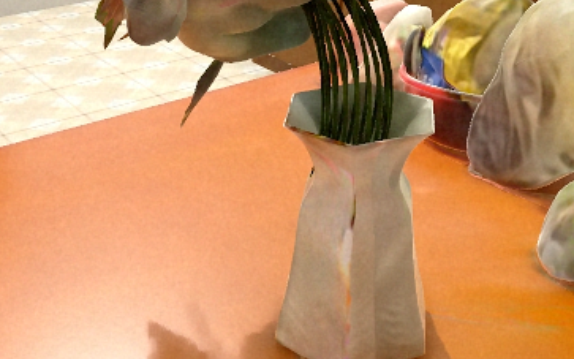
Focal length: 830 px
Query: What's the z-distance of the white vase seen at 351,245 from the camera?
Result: Approx. 51.9 cm.
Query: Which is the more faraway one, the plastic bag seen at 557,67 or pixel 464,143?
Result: Pixel 464,143.
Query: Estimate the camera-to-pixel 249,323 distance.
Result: Approx. 59.9 cm.
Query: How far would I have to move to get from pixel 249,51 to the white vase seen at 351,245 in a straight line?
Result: Approx. 13.9 cm.
